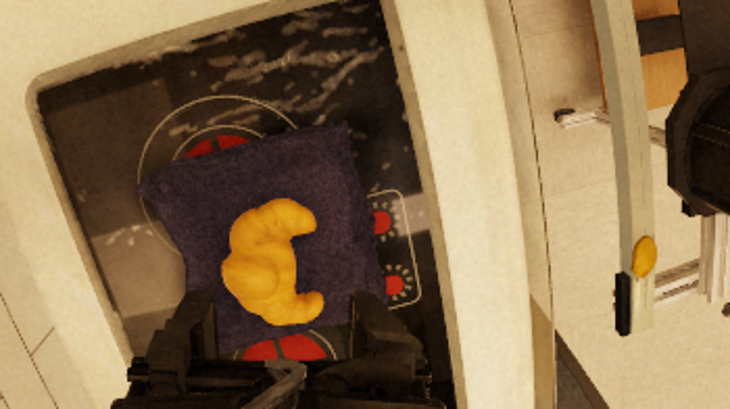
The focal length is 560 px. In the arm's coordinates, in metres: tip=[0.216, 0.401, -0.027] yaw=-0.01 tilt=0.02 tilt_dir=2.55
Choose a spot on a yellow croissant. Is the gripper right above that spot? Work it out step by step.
Yellow croissant: pixel (263, 284)
Going straight down, the gripper lands at: (282, 273)
Offset right in the image ≈ -0.008 m
Offset up in the image ≈ -0.002 m
Image right, in the arm's axes = (cos(yaw), sin(yaw)) = (cos(-0.01), sin(-0.01)) = (1.000, -0.010)
Image up, in the arm's axes = (-sin(yaw), cos(yaw)) = (0.010, 1.000)
Move = offset right * image right + offset up * image up = -0.008 * (1.000, -0.010) + (-0.002) * (0.010, 1.000) = (-0.008, -0.002) m
Target = tip + move = (0.216, 0.401) + (-0.008, -0.002) = (0.208, 0.399) m
Length of the move = sqrt((-0.008)^2 + (-0.002)^2) = 0.008 m
Lined up (within 0.02 m)? 0.008 < 0.02, so yes
